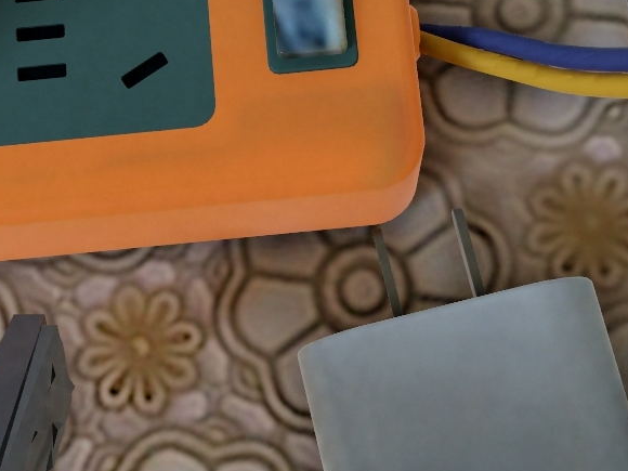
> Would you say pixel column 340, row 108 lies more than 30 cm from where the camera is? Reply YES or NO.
NO
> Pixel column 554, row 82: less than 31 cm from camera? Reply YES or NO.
YES
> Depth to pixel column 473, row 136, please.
Approximately 18.5 cm
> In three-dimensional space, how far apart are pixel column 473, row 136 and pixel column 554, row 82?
Approximately 2.6 cm
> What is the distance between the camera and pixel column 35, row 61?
Approximately 16.3 cm
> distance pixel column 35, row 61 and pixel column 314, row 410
Approximately 6.7 cm
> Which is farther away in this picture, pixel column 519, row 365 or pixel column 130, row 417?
Pixel column 130, row 417
